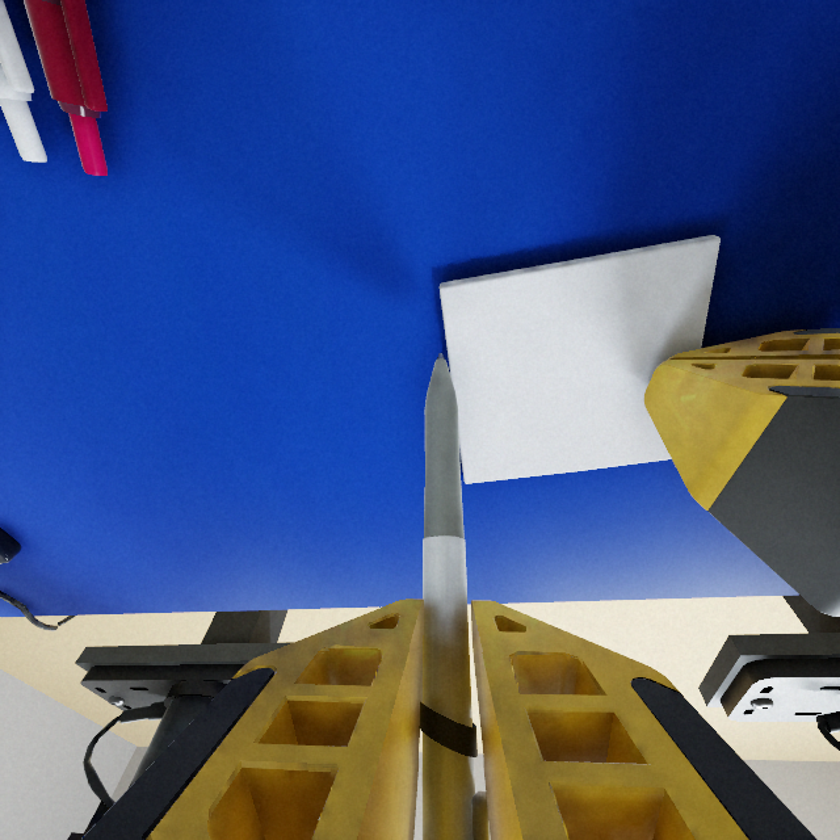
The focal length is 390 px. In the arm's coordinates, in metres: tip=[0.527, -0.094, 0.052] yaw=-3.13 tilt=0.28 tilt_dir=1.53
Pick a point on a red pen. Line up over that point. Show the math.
Red pen: at (72, 61)
Where the gripper would land: (446, 597)
Gap right in the picture ≈ -0.077 m
Gap up in the picture ≈ 0.106 m
Picture right, in the arm's axes = (cos(yaw), sin(yaw)) = (cos(-3.13), sin(-3.13)) = (-1.000, -0.012)
Picture up, in the arm's axes = (-sin(yaw), cos(yaw)) = (0.012, -1.000)
Move = gap right × picture right + gap up × picture up = -0.077 × (-1.000, -0.012) + 0.106 × (0.012, -1.000) = (0.078, -0.105) m
Goal = tip + move = (0.527, -0.094) + (0.078, -0.105) = (0.605, -0.199) m
Distance to move = √(0.078² + (-0.105)²) = 0.131 m
Lined up to begin with (within 0.02 m)? 0.131 ≥ 0.02, so no
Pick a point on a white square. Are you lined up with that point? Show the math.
White square: at (559, 383)
Where the gripper would land: (446, 597)
Gap right in the picture ≈ 0.038 m
Gap up in the picture ≈ 0.018 m
Picture right, in the arm's axes = (cos(yaw), sin(yaw)) = (cos(-3.13), sin(-3.13)) = (-1.000, -0.012)
Picture up, in the arm's axes = (-sin(yaw), cos(yaw)) = (0.012, -1.000)
Move = gap right × picture right + gap up × picture up = 0.038 × (-1.000, -0.012) + 0.018 × (0.012, -1.000) = (-0.038, -0.018) m
Goal = tip + move = (0.527, -0.094) + (-0.038, -0.018) = (0.489, -0.112) m
Distance to move = √((-0.038)² + (-0.018)²) = 0.042 m
Lined up (within 0.02 m)? 0.042 ≥ 0.02, so no
